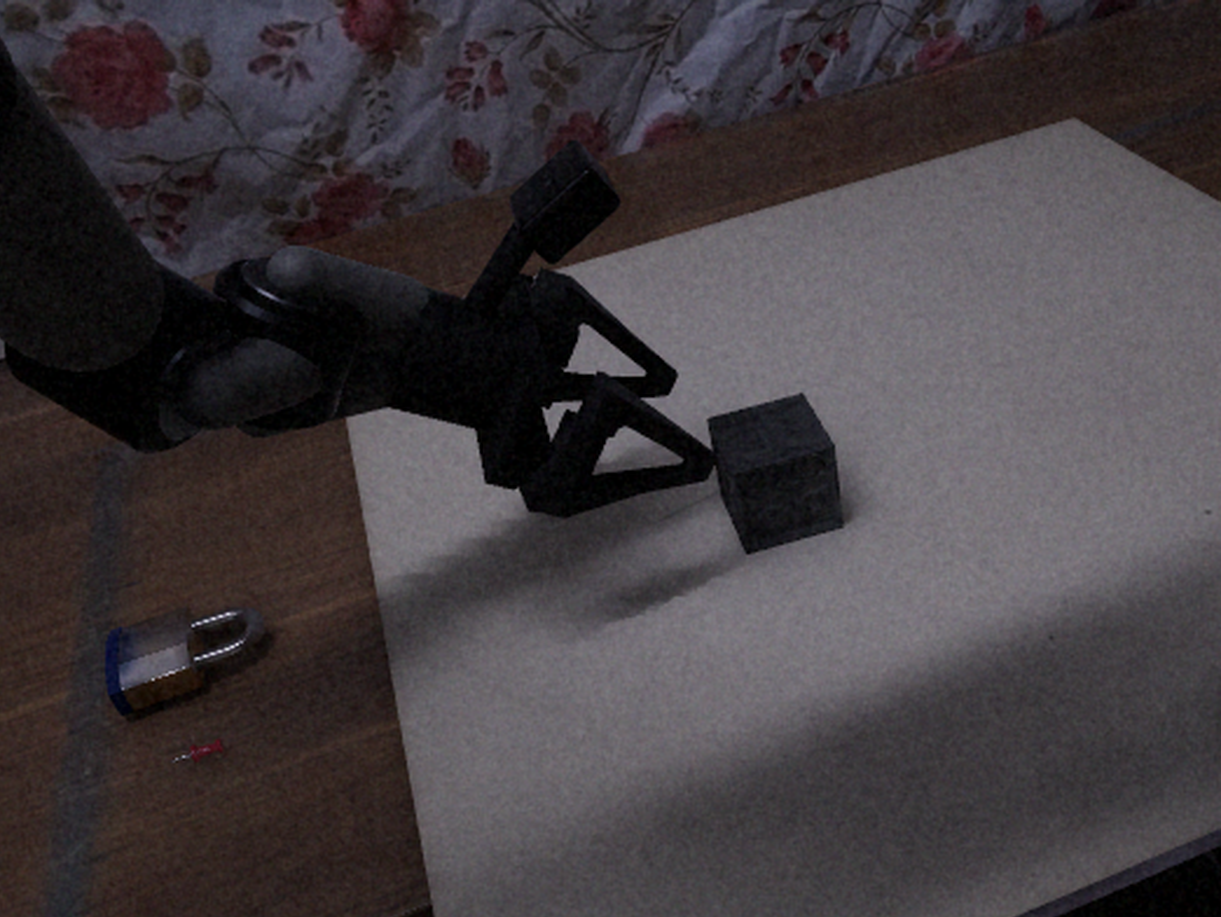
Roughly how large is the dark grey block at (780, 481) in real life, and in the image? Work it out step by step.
Physical size ≈ 7.4 cm
Edge pixels: (760, 404), (795, 539)
Size in pixels = √((795 − 760)² + (539 − 404)²) = 139 px
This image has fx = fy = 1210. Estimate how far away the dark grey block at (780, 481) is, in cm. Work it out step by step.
Distance = focal length × physical size ÷ size in pixels = 1210 × 7.4 ÷ 139 = 64.4 cm
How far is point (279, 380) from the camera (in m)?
0.458
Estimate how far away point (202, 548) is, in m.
0.721
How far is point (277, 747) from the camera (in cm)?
58.3
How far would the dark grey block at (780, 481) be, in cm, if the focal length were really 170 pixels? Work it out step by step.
Distance = focal length × physical size ÷ size in pixels = 170 × 7.4 ÷ 139 = 9.1 cm
